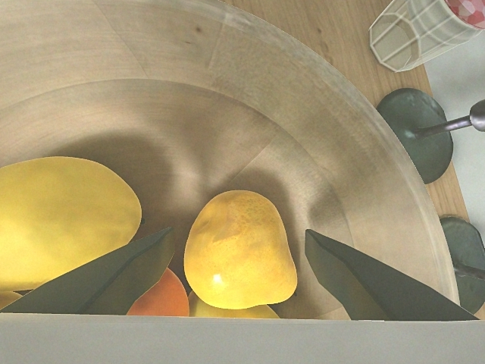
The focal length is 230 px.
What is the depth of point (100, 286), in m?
0.077
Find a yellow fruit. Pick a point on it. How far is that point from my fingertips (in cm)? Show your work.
Where the fingertips would meet: at (239, 243), depth ≈ 15.1 cm
Yellow fruit: at (245, 263), depth ≈ 12.2 cm
Ahead = object depth − fingertip depth = 12.2 − 15.1 = -2.9 cm
Right of the fingertips ≈ 0.3 cm
Down from the fingertips ≈ 0.3 cm
Distance = √(ahead² + right² + down²) = √((-2.9)² + 0.3² + 0.3²) = 2.9 cm
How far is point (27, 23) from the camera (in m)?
0.100
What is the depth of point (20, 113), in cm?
12.3
